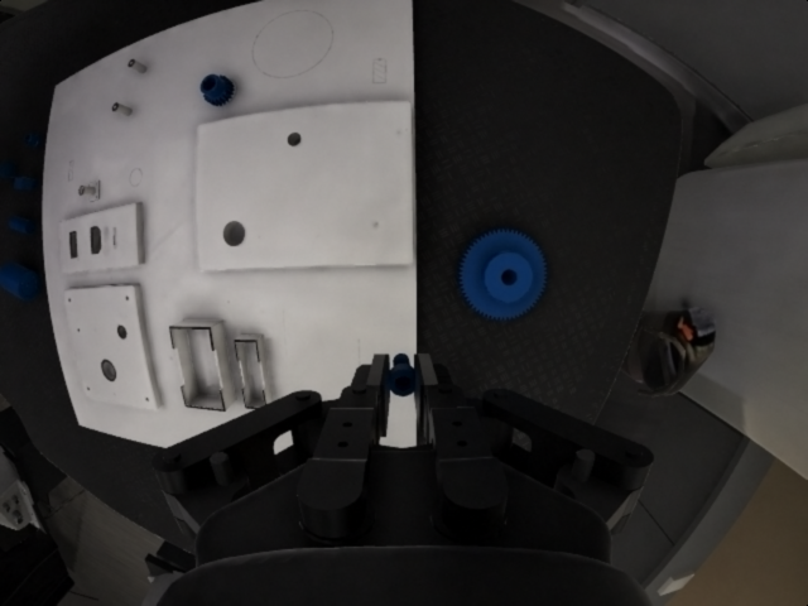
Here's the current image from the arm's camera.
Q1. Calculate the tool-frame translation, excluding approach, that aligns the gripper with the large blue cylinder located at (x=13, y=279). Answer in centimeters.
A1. left by 41.3 cm / up by 4.9 cm

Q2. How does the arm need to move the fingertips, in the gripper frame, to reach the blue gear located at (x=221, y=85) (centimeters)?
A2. left by 12.6 cm / up by 17.6 cm / forward by 7.0 cm

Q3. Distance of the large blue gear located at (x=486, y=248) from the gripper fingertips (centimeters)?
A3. 11.4 cm

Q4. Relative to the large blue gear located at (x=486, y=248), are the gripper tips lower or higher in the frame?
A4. lower

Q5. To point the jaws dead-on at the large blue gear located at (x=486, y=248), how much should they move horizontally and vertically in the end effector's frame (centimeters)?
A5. right by 5.6 cm / up by 5.5 cm

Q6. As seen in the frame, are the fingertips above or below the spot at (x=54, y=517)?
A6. above

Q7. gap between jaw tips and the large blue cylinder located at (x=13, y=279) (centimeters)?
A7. 42.0 cm

